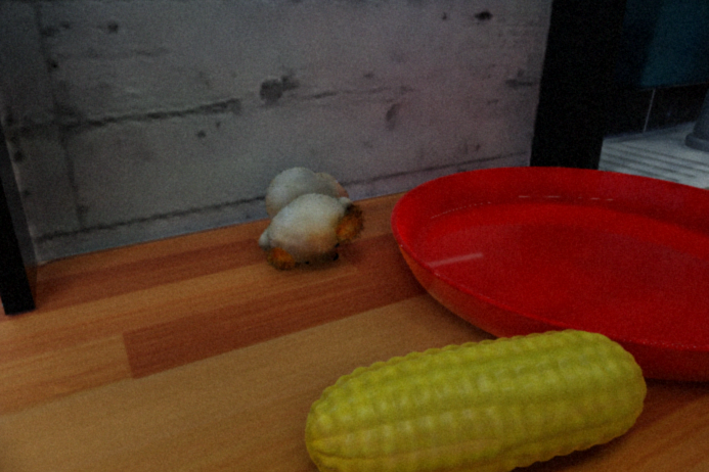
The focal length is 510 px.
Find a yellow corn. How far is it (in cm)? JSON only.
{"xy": [395, 430], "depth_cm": 11.6}
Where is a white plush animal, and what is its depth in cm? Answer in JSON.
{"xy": [311, 222], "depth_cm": 22.4}
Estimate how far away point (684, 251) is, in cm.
24.1
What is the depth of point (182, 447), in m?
0.145
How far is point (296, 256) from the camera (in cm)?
23.5
